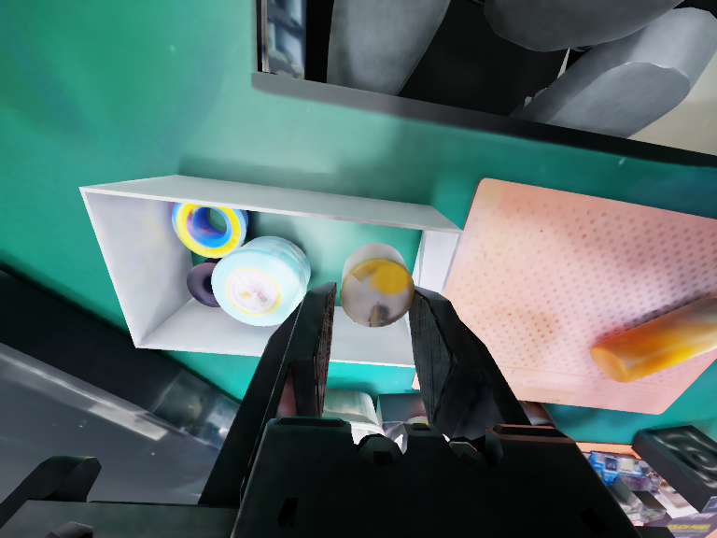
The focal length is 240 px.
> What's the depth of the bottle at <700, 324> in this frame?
roughly 17 centimeters
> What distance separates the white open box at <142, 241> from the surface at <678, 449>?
roughly 49 centimeters
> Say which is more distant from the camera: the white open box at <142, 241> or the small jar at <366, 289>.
the white open box
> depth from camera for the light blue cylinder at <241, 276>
roughly 14 centimeters
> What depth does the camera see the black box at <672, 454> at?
roughly 24 centimeters
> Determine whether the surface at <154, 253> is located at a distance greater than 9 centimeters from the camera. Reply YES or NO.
YES
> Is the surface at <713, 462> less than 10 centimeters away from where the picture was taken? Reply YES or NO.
NO
